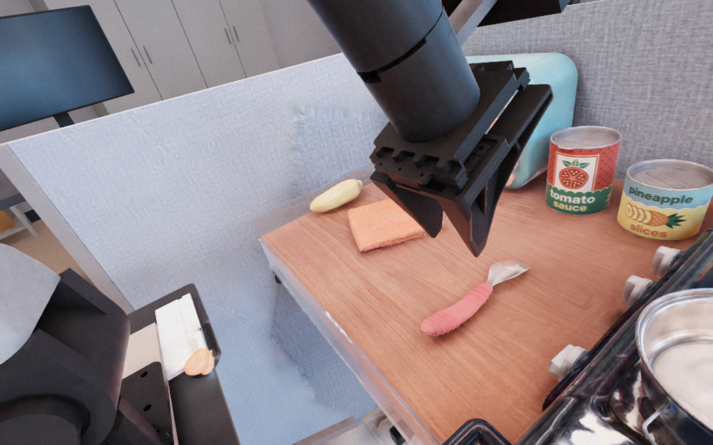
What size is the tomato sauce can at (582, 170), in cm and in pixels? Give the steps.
True span ≈ 10.3 cm
Edges: (579, 214), (587, 125)
Span in the image = √((587 − 579)² + (214 − 125)²) = 89 px
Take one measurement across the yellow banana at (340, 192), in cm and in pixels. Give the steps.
True span ≈ 9.5 cm
Edges: (309, 208), (362, 183)
Span in the image = √((362 − 309)² + (208 − 183)²) = 59 px
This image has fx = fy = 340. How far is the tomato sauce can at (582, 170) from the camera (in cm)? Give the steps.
Distance from the camera = focal length × true span ÷ span in the image = 340 × 10.3 ÷ 89 = 39.3 cm
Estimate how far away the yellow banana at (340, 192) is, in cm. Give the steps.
Distance from the camera = focal length × true span ÷ span in the image = 340 × 9.5 ÷ 59 = 54.7 cm
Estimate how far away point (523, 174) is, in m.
0.431
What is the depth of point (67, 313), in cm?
18.7
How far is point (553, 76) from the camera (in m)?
0.396
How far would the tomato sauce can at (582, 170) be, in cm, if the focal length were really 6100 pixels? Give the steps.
Distance from the camera = focal length × true span ÷ span in the image = 6100 × 10.3 ÷ 89 = 706.0 cm
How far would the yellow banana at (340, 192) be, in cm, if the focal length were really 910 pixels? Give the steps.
Distance from the camera = focal length × true span ÷ span in the image = 910 × 9.5 ÷ 59 = 146.5 cm
